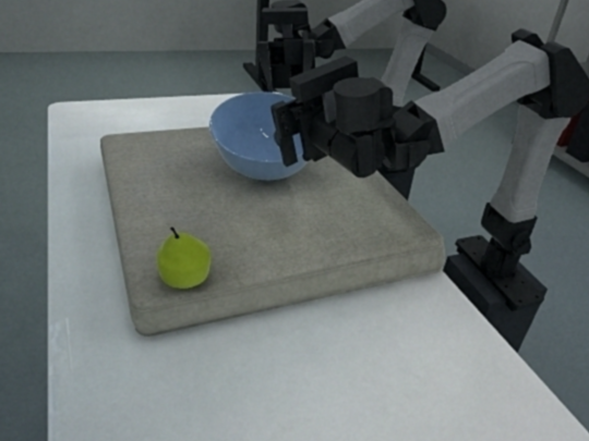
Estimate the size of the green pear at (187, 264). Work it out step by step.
Actual size ≈ 7.1 cm
Edge pixels: (158, 249), (207, 274)
Size in pixels = √((207 - 158)² + (274 - 249)²) = 55 px
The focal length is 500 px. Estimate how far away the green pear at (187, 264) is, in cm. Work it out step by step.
Distance = focal length · actual size / size in pixels = 500 · 7.1 / 55 = 64.5 cm
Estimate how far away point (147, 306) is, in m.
0.64
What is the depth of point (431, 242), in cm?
82.8
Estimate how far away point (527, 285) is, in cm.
93.6
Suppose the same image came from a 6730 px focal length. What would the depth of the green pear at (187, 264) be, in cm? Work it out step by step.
Distance = focal length · actual size / size in pixels = 6730 · 7.1 / 55 = 868.8 cm
